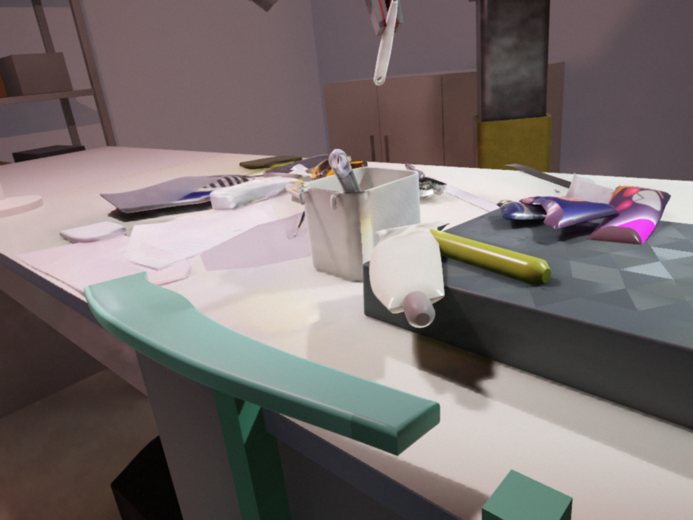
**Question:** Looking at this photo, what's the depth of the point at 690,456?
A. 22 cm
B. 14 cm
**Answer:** A

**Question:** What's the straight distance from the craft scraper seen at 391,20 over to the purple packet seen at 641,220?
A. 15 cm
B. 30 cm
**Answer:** B

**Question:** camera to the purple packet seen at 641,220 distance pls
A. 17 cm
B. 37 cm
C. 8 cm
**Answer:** B

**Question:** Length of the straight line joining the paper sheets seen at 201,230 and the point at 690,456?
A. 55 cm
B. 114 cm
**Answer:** A

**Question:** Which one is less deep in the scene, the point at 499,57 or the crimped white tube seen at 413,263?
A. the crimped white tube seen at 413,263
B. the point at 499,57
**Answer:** A

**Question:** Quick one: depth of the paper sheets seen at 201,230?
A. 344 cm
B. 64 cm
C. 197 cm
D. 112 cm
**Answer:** B

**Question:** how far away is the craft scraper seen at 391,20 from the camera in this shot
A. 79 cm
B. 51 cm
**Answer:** B

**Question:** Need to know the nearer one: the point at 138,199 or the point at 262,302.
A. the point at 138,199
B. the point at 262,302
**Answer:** B

